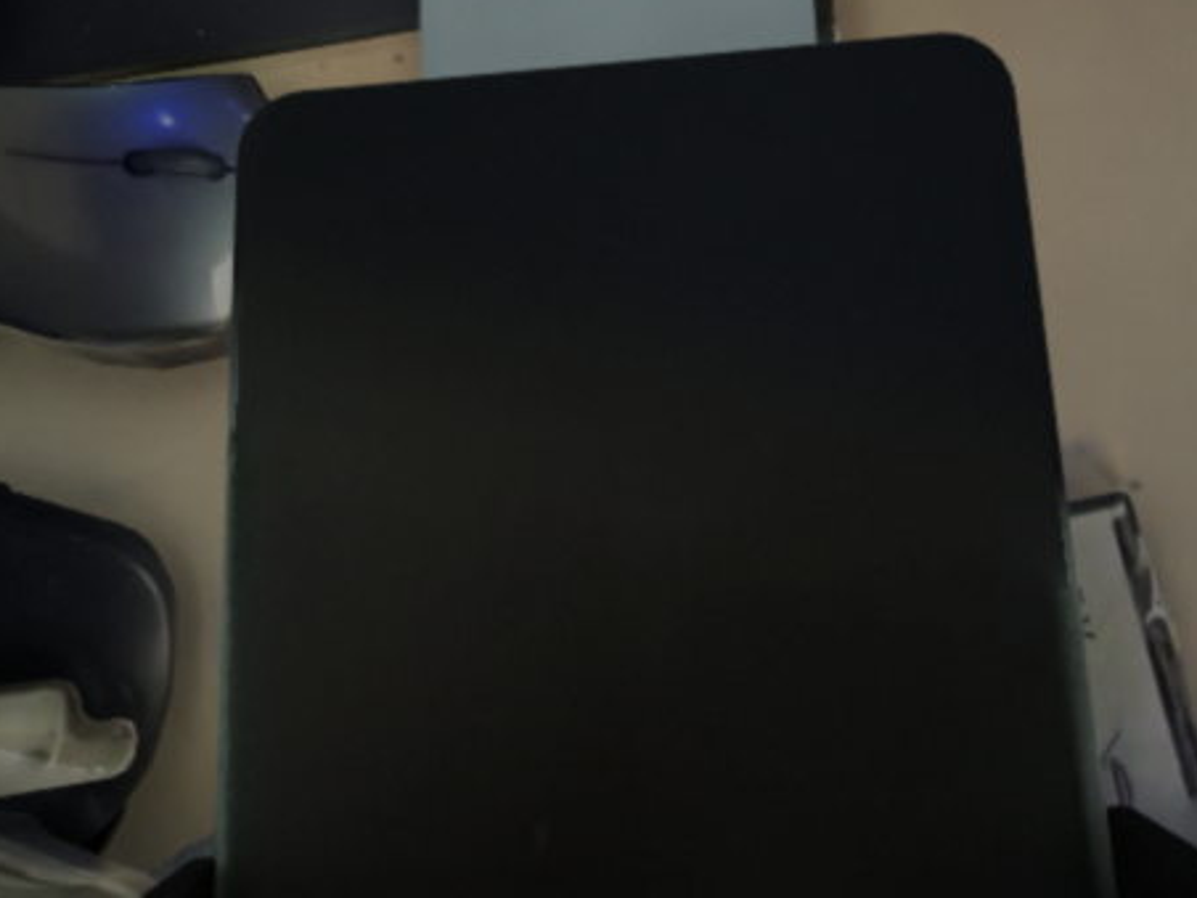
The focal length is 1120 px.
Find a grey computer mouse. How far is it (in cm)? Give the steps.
Location: (136, 162)
Endpoints: (46, 349), (85, 85)
Apparent size = √((85 − 46)² + (349 − 85)²) = 267 px
Actual size ≈ 4.8 cm
Depth = focal length × actual size ÷ apparent size = 1120 × 4.8 ÷ 267 = 20.1 cm
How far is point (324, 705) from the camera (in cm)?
10.2
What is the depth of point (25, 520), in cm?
18.6
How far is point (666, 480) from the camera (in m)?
0.107
